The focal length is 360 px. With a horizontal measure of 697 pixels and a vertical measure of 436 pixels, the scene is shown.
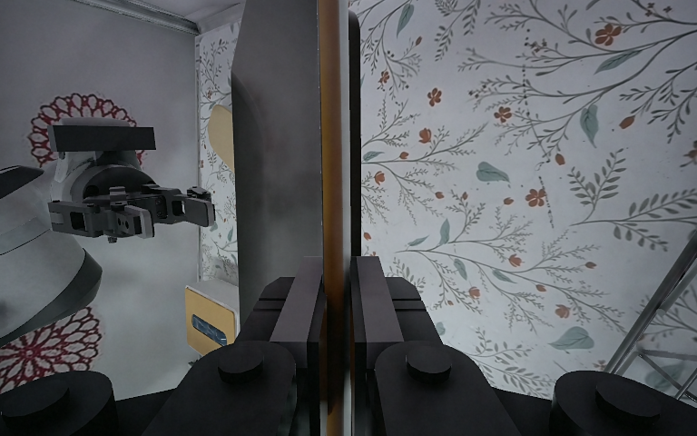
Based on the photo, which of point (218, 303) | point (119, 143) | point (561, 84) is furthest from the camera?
point (218, 303)

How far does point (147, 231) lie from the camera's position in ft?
0.906

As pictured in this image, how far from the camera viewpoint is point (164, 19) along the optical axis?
669 mm

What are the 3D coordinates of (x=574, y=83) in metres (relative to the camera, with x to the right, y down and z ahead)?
(0.182, -0.109, 0.292)

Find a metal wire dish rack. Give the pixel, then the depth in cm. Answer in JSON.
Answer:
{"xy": [659, 305], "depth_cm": 18.2}

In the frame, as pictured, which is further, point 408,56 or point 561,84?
point 408,56

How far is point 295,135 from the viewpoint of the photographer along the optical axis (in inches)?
5.30

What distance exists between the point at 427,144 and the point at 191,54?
0.599m

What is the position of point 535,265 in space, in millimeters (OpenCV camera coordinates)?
(167, 43, 323)

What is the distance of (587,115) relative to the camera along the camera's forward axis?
0.945ft

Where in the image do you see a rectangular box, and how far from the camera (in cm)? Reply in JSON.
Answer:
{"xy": [213, 328], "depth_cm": 60.5}

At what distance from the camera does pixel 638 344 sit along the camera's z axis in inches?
11.01

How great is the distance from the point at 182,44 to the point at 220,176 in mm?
295

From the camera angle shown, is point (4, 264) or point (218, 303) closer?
point (4, 264)

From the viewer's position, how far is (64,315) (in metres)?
0.437

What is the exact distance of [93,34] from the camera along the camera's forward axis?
621 millimetres

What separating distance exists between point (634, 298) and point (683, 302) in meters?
0.028

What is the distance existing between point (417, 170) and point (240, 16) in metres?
0.443

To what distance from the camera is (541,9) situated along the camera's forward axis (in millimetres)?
302
